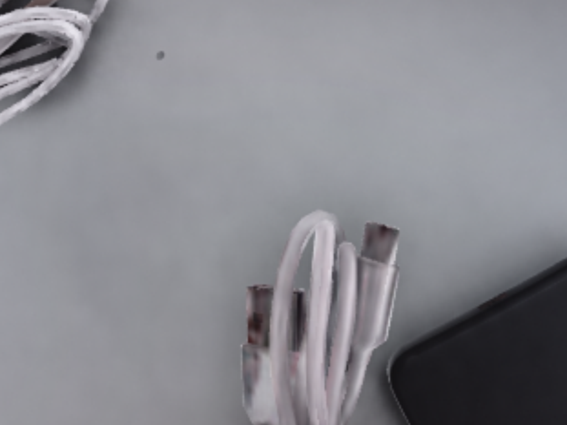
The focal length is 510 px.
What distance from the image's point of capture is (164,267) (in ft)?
0.50

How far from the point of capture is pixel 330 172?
0.482 ft

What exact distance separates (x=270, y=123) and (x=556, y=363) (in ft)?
0.36

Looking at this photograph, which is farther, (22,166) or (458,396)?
(22,166)

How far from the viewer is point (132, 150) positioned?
15.4 cm

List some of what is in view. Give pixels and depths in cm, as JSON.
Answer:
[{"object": "white cable", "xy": [6, 28], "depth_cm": 13.9}, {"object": "tied cable", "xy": [345, 316], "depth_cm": 9.2}]

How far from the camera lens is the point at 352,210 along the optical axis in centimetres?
14.6

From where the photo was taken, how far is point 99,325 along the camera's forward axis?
0.16m

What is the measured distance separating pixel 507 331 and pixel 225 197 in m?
0.09

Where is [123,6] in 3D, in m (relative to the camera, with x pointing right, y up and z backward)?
(-0.054, 0.068, -0.155)

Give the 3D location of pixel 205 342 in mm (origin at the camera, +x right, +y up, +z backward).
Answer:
(-24, -39, -151)

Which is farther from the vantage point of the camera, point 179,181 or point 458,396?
point 179,181

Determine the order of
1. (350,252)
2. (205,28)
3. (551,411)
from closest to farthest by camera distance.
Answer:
(350,252)
(551,411)
(205,28)

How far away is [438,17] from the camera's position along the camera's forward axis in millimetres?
143

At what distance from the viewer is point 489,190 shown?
14.1cm

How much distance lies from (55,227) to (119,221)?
24 millimetres

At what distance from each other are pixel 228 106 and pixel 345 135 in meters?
0.04

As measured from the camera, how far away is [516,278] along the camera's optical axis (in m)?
0.14
